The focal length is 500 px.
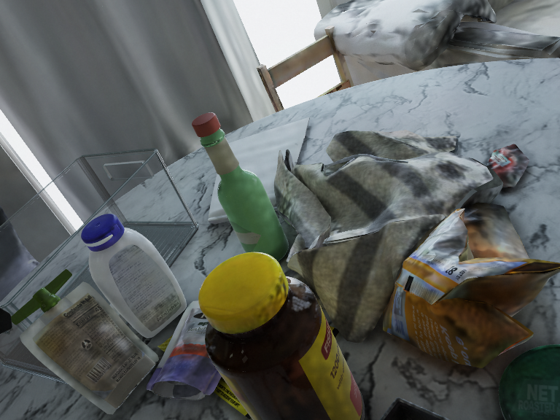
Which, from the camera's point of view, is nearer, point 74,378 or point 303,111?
point 74,378

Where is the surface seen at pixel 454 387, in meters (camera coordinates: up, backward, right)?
(-0.134, -0.378, 0.132)

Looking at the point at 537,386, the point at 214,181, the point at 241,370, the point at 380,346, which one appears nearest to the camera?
the point at 241,370

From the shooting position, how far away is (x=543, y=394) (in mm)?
345

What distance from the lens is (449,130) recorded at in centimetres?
64.6

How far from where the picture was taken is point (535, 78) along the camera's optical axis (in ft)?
2.20

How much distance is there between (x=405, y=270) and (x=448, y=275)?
0.05m

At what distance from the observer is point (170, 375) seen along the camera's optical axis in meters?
0.45

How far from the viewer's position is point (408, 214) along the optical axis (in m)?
0.46

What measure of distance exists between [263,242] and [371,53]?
1047mm

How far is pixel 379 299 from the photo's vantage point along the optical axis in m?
0.42

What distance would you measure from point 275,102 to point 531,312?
4.083 feet

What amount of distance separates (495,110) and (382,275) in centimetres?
34.4

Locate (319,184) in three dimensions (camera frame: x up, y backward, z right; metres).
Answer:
(0.028, -0.559, 0.044)

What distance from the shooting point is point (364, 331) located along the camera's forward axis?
1.423ft

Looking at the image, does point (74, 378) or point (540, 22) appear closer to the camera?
point (74, 378)

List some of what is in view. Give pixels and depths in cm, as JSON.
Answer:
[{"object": "green bottle", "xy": [239, 182], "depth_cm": 51.2}, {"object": "striped cloth", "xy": [357, 187], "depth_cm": 52.9}]

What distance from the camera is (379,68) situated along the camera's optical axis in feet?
5.68
